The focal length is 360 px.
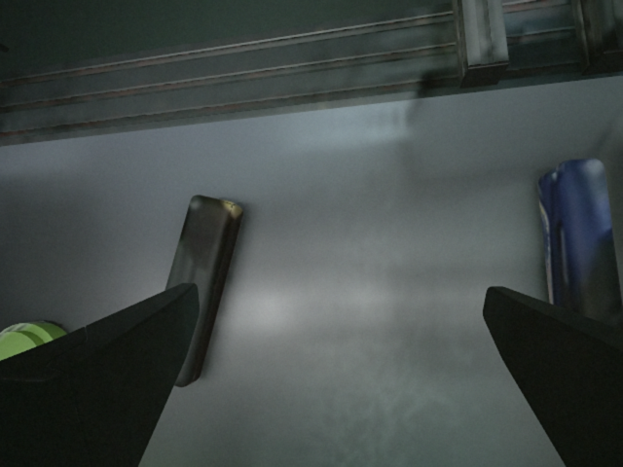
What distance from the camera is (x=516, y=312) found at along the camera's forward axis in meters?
0.093

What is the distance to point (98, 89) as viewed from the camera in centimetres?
37.6

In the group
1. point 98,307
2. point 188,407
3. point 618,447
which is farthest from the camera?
point 98,307

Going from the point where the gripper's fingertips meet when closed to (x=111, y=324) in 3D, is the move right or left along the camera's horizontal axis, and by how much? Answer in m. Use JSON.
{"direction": "left", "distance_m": 0.051}

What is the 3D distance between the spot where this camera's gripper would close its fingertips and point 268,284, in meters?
0.208

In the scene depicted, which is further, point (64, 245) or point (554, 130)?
point (64, 245)

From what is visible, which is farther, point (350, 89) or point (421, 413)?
point (350, 89)

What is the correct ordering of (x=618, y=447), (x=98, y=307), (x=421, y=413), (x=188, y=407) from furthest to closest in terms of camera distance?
(x=98, y=307), (x=188, y=407), (x=421, y=413), (x=618, y=447)

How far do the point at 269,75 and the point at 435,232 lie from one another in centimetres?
21.6

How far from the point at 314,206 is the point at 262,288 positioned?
0.274 feet

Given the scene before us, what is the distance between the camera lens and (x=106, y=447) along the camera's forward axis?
0.220 feet

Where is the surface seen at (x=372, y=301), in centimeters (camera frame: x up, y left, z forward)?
(-5.5, -4.9, 29.4)

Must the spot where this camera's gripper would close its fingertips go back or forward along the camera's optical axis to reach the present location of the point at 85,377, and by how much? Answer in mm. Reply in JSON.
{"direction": "back", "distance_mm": 50}

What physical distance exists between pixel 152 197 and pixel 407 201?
0.233 metres

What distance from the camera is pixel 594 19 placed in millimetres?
271

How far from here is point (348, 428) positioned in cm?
28.4

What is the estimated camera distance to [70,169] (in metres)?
0.364

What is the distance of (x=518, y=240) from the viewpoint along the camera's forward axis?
0.280m

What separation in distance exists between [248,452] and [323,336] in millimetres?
112

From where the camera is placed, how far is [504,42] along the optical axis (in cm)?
27.6

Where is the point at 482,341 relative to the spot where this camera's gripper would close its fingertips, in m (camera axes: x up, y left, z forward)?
(-0.061, -0.120, 0.165)

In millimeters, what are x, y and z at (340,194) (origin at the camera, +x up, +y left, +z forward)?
(34, -25, 310)

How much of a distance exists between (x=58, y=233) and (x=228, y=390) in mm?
228

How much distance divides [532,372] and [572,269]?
185mm

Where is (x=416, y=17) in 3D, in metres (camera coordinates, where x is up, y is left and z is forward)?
(0.193, -0.093, 0.324)

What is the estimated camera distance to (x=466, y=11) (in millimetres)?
285
